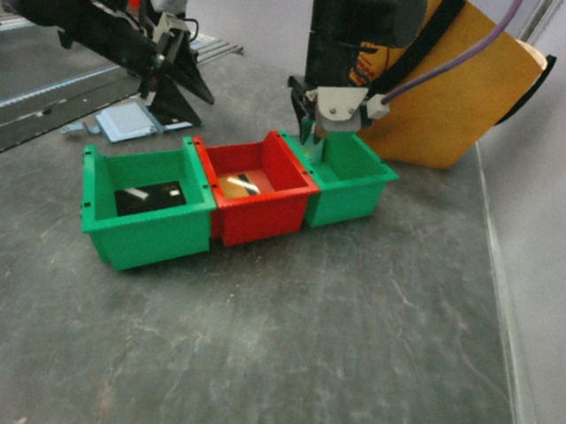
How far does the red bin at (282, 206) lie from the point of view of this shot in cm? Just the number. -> 35.4
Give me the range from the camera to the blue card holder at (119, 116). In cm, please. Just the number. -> 52.4
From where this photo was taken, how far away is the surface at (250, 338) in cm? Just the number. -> 29.3
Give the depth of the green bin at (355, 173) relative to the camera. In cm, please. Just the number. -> 46.2
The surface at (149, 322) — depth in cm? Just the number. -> 29.0
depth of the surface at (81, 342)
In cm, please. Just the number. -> 26.9
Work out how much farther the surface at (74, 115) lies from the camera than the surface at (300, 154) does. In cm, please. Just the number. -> 13.1
